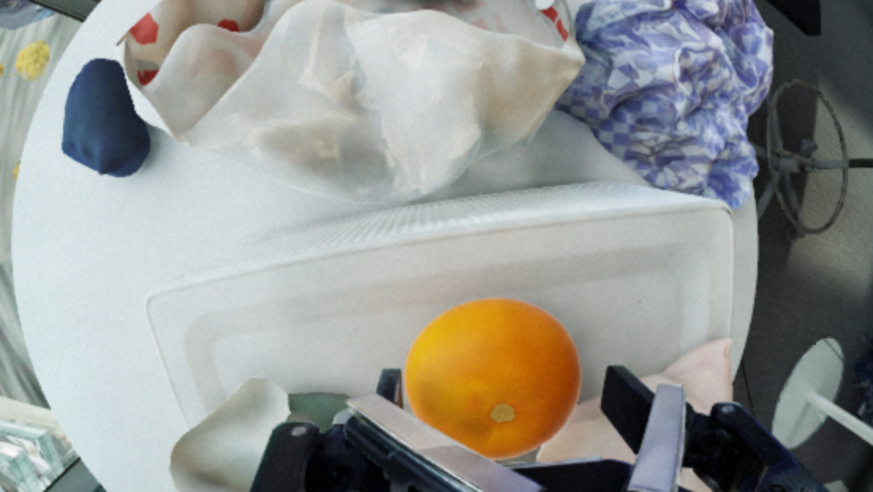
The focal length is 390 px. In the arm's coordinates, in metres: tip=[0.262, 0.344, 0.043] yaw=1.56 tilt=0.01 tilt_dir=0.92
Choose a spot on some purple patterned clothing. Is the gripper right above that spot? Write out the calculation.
Purple patterned clothing: pixel (682, 15)
Spot straight below the gripper: (490, 347)
Gap right in the image ≈ 0.169 m
Gap up in the image ≈ 0.248 m
Image right, in the arm's axes = (cos(yaw), sin(yaw)) = (cos(1.56), sin(1.56)) = (0.011, 1.000)
Image up, in the arm's axes = (-sin(yaw), cos(yaw)) = (-1.000, 0.011)
Move = gap right × image right + gap up × image up = 0.169 × (0.011, 1.000) + 0.248 × (-1.000, 0.011) = (-0.246, 0.172) m
Target = tip + move = (0.262, 0.344) + (-0.246, 0.172) = (0.016, 0.516) m
Length of the move = √((-0.246)² + 0.172²) = 0.300 m
Lined up (within 0.02 m)? 0.300 ≥ 0.02, so no
